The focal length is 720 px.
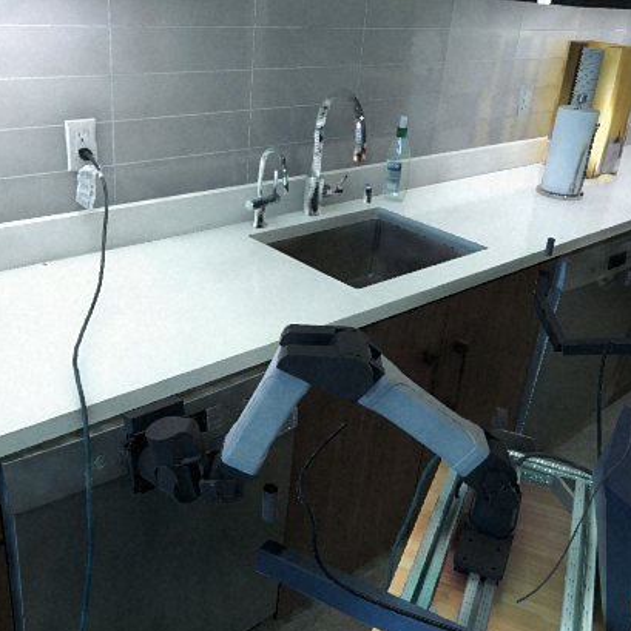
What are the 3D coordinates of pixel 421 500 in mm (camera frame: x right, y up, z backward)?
(303, -529, -2097)

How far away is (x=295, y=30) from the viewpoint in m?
1.892

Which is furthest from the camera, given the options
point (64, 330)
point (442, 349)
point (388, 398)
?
point (442, 349)

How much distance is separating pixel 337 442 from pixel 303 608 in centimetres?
52.9

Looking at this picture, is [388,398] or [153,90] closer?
[388,398]

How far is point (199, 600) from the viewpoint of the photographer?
1.528 m

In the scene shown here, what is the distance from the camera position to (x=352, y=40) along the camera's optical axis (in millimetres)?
2046

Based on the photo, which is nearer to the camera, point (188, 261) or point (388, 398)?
point (388, 398)

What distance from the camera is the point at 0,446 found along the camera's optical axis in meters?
1.060

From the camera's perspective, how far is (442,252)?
82.99 inches

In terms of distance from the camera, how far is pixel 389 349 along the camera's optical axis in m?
1.690

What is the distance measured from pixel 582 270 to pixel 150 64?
4.458 ft

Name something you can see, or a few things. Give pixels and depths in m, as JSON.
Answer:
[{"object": "paper towel roll", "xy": [568, 139], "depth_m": 2.414}]

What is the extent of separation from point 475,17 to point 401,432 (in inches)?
55.87

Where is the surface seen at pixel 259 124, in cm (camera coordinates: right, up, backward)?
(-15.2, 52.0, -193.1)

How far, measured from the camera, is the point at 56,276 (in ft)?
5.148

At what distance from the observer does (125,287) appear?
155.0cm

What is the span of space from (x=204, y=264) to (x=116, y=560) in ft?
2.296
